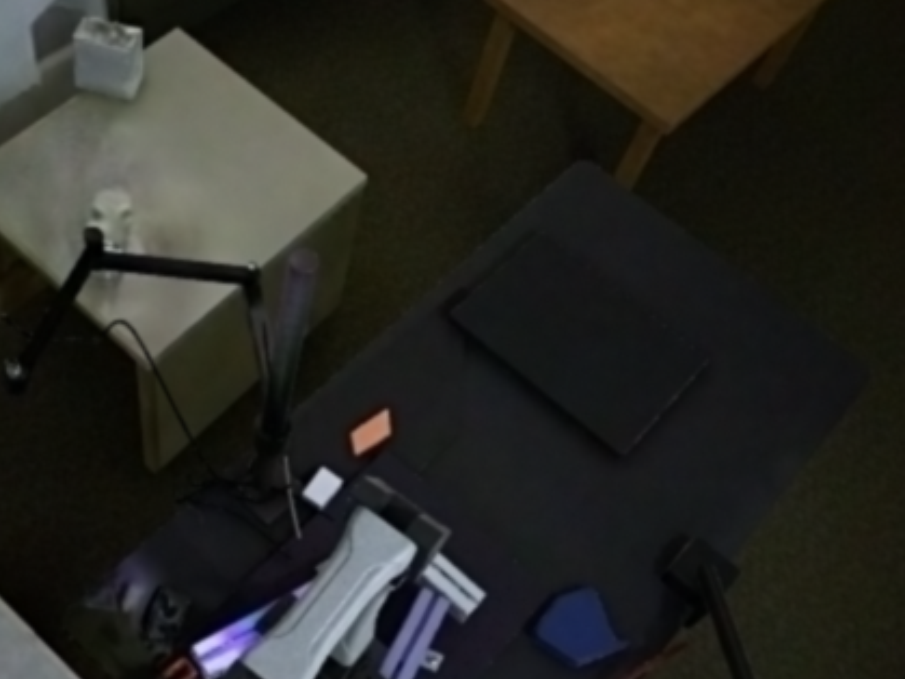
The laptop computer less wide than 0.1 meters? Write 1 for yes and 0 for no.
0
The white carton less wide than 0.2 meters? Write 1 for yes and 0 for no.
1
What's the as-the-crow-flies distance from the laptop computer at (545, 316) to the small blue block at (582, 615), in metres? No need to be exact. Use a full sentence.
distance from the laptop computer at (545, 316) to the small blue block at (582, 615) is roughly 0.5 meters
